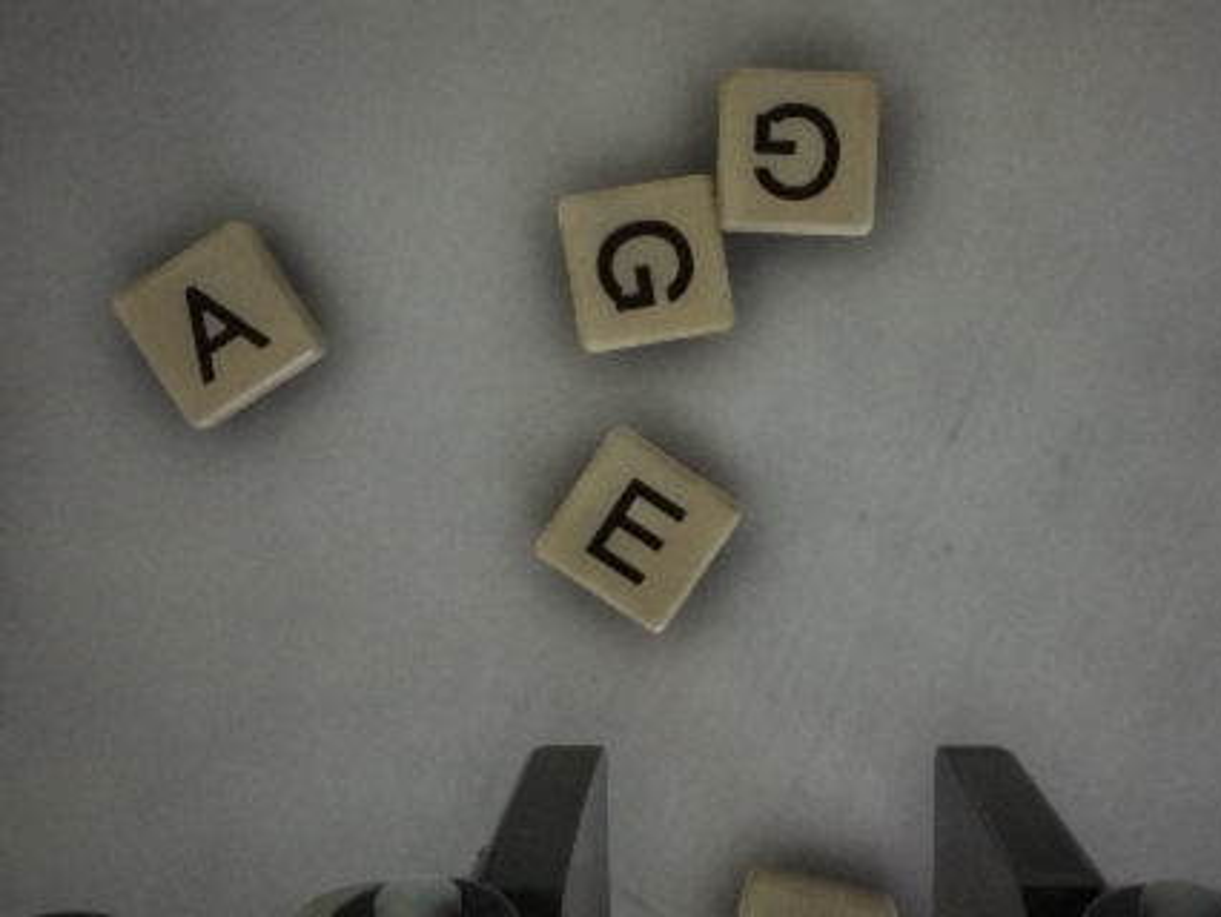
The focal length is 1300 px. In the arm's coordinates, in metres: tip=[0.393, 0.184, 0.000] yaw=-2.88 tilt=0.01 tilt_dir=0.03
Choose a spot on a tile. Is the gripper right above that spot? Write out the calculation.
Tile: pixel (247, 330)
Going straight down, the gripper lands at: (769, 719)
Error right in the picture ~ -0.064 m
Error up in the picture ~ 0.049 m
Picture right, in the arm's axes = (cos(yaw), sin(yaw)) = (cos(-2.88), sin(-2.88)) = (-0.966, -0.259)
Picture up, in the arm's axes = (-sin(yaw), cos(yaw)) = (0.259, -0.966)
Move = error right * picture right + error up * picture up = -0.064 * (-0.966, -0.259) + 0.049 * (0.259, -0.966) = (0.075, -0.031) m
New position = tip + move = (0.393, 0.184) + (0.075, -0.031) = (0.468, 0.153) m
Distance to move = sqrt(0.075**2 + (-0.031)**2) = 0.081 m
Lined up (within 0.02 m)? 0.081 >= 0.02, so no
